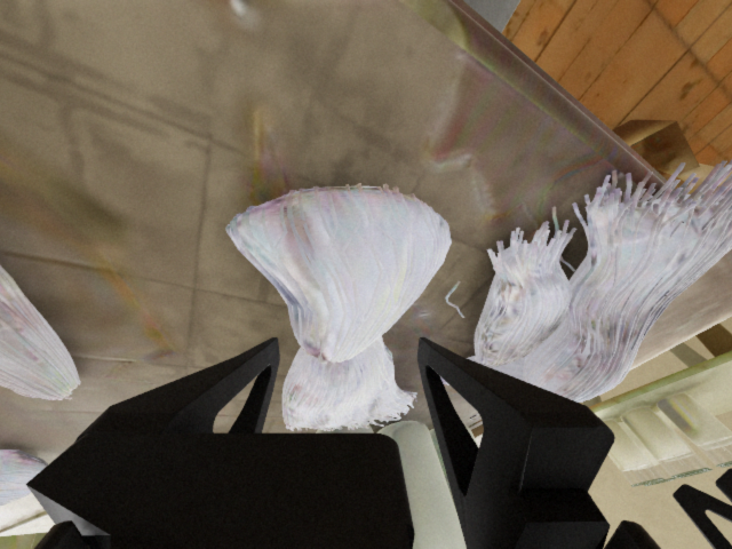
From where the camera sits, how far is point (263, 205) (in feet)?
0.31

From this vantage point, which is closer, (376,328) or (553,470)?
(553,470)

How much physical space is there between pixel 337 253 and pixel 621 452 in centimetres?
112.3

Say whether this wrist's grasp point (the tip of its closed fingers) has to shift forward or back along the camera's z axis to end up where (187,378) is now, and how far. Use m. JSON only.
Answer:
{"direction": "back", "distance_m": 0.061}

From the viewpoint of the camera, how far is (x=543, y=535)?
0.208 ft

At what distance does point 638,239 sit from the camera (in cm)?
14.7

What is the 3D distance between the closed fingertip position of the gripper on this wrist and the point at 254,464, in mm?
88

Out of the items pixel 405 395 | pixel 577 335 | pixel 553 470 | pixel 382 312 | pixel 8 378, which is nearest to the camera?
pixel 553 470

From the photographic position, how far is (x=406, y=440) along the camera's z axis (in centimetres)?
31.8

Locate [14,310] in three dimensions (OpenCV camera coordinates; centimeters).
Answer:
(-16.6, 1.7, 10.8)

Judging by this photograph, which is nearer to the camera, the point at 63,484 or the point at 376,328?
the point at 63,484

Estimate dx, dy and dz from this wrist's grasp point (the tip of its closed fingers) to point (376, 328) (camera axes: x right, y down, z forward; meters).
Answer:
(0.014, -0.016, -0.030)

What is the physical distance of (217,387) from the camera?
7.3cm

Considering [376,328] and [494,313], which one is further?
[494,313]

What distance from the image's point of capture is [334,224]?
0.09m

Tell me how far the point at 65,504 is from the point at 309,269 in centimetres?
7.4

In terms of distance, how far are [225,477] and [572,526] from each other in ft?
0.26

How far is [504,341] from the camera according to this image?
19.1 cm

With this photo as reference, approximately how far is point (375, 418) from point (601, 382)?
0.585 ft

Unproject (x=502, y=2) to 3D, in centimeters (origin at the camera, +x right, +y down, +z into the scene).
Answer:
(22.9, -46.5, 45.8)

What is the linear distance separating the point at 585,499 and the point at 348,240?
0.304 feet

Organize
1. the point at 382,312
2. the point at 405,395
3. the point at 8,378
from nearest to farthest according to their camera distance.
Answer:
the point at 382,312, the point at 8,378, the point at 405,395

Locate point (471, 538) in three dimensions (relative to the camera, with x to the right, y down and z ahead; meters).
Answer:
(0.033, 0.086, 0.086)

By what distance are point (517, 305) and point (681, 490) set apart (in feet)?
0.75

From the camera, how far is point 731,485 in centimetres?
16.3

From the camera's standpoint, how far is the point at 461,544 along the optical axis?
26.0 centimetres

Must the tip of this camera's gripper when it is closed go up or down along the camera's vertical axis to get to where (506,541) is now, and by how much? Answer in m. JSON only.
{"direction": "down", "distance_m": 0.029}
